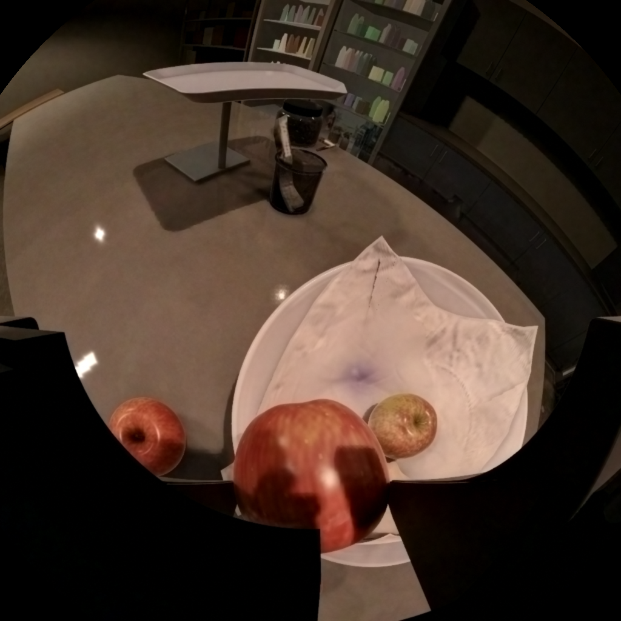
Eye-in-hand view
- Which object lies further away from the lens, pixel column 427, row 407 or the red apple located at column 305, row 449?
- pixel column 427, row 407
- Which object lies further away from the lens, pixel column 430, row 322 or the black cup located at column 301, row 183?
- the black cup located at column 301, row 183
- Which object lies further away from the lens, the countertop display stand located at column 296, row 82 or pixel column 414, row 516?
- the countertop display stand located at column 296, row 82
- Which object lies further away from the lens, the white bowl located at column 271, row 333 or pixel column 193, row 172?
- pixel column 193, row 172
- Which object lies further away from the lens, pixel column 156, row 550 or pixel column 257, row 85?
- pixel column 257, row 85
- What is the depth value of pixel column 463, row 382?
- about 10.9 inches
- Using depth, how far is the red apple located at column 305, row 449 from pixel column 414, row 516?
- about 2.0 inches
